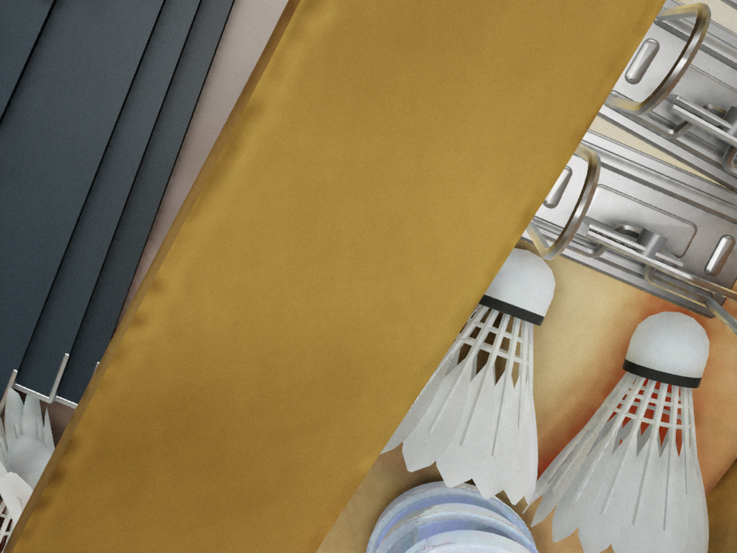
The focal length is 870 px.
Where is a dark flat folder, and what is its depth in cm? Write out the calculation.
Location: (93, 348)
Opposite edges: (130, 195), (159, 206)
Apparent span = √((159 - 130)² + (206 - 195)²) = 31 px
Actual span ≈ 1.1 cm
Depth = focal length · actual span / apparent span = 870 · 1.1 / 31 = 30.9 cm
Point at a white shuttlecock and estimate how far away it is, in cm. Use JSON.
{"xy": [660, 515], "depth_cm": 28.1}
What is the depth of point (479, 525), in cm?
31.8
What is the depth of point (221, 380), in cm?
14.7
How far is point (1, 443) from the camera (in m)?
0.321
